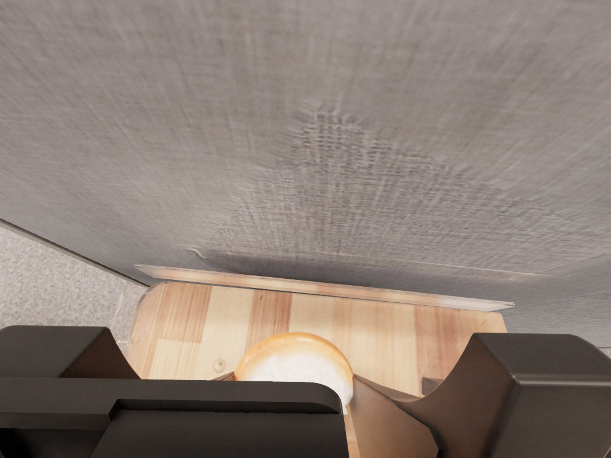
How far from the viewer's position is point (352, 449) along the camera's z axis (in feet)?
0.618

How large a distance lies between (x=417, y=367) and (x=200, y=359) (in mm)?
152

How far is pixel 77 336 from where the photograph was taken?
4.8 cm

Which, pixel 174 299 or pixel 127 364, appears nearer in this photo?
pixel 127 364

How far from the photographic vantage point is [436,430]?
0.065 metres

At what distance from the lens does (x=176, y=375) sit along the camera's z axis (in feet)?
0.648

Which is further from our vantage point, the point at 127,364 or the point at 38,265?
the point at 38,265

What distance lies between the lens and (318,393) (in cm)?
3.9

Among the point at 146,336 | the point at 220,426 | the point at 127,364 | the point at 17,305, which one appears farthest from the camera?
the point at 17,305

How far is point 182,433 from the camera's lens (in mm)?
35

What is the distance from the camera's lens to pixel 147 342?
0.204 metres

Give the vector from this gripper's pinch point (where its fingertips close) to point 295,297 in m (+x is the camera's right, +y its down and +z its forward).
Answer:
(0.000, -0.025, 0.072)

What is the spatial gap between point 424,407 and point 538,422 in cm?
2.8

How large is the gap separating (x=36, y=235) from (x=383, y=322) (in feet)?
1.041

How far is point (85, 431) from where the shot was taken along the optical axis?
0.039 metres

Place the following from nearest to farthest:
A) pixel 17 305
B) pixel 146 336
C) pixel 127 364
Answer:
pixel 127 364 < pixel 146 336 < pixel 17 305

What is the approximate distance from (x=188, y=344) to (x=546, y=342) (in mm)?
208

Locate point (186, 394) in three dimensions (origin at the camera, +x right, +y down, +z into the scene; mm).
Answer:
(-16, 22, 38)

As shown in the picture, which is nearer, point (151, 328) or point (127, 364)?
point (127, 364)

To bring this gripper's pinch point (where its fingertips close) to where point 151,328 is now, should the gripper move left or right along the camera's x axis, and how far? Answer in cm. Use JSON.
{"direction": "left", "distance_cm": 10.4}

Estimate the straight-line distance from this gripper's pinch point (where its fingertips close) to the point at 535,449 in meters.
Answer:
0.118

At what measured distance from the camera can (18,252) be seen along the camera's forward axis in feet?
2.667

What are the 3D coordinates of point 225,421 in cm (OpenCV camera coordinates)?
(-1.0, 2.4, 3.6)

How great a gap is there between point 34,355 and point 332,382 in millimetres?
120

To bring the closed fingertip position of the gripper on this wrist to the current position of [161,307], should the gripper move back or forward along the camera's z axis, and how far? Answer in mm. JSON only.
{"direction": "forward", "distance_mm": 63}

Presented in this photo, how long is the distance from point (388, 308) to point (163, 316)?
0.166 metres

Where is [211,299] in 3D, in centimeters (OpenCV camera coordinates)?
(-7.1, 5.3, 21.8)
